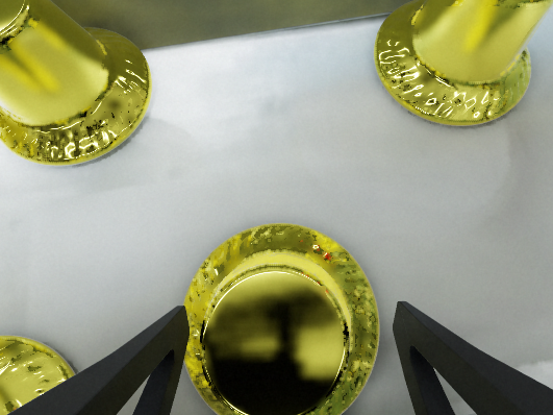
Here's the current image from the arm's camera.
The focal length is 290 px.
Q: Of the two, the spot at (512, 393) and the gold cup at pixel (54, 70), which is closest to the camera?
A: spot at (512, 393)
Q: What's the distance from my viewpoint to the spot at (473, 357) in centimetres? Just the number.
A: 6.7
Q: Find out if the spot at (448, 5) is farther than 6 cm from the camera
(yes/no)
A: Yes
